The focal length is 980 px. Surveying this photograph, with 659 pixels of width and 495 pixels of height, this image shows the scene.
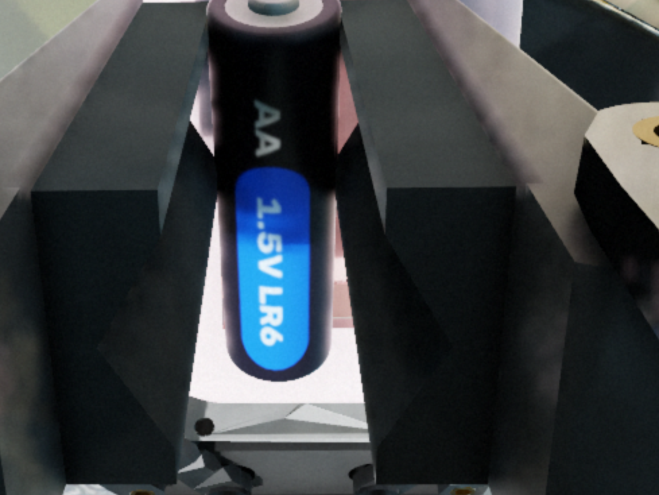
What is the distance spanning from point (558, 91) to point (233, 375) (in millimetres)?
87

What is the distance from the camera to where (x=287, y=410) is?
0.22 m

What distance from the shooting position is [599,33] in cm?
31.2

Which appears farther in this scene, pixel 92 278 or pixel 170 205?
pixel 170 205

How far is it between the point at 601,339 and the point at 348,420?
0.18m

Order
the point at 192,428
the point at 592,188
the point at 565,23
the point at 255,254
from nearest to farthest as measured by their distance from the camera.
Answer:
the point at 592,188
the point at 255,254
the point at 192,428
the point at 565,23

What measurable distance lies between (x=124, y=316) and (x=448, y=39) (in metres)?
0.04

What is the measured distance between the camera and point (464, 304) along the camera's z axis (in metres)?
0.06

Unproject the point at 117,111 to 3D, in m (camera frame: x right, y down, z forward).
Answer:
(-0.015, -0.010, 0.070)

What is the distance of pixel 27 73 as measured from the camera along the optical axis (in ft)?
0.25

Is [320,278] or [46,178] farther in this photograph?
[320,278]

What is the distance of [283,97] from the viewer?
0.10 meters

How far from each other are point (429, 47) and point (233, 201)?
3.2cm

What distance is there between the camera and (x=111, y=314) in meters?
0.06

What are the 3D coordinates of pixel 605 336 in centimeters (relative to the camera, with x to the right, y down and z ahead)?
(1.3, 0.4, 4.8)

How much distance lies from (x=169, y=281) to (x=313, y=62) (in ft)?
0.10

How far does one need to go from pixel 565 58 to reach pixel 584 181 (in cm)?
28.1

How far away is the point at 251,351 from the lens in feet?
0.40

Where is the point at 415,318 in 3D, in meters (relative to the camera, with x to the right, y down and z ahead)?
(0.006, 0.005, 0.070)

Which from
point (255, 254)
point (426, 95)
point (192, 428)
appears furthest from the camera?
point (192, 428)

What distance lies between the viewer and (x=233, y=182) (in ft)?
0.35

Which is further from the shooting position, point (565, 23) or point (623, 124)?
point (565, 23)

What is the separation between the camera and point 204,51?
0.09m
